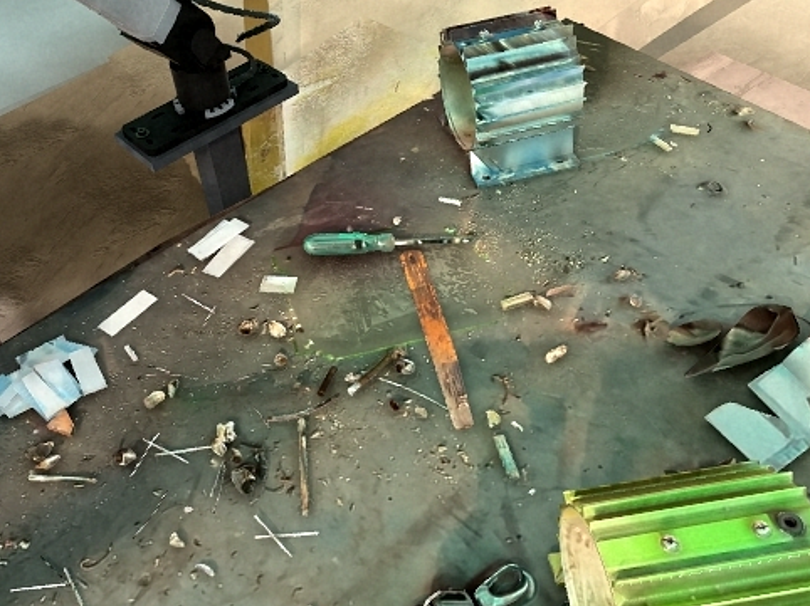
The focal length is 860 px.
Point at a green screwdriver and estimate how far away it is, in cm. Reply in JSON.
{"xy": [387, 244], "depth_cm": 82.0}
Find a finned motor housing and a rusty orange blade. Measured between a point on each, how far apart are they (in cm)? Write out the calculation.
Finned motor housing: pixel (510, 76), depth ≈ 83.2 cm
Rusty orange blade: pixel (436, 316), depth ≈ 76.7 cm
Difference in the image plane ≈ 24.0 cm
Depth difference = 83.2 − 76.7 = 6.5 cm
Distance = √(difference in the image plane² + depth difference²) = √(24.0² + 6.5²) = 24.9 cm
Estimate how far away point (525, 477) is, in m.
0.65
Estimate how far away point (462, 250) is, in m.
0.83
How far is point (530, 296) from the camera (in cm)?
77.1
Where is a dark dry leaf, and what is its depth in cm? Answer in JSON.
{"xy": [773, 328], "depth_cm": 71.7}
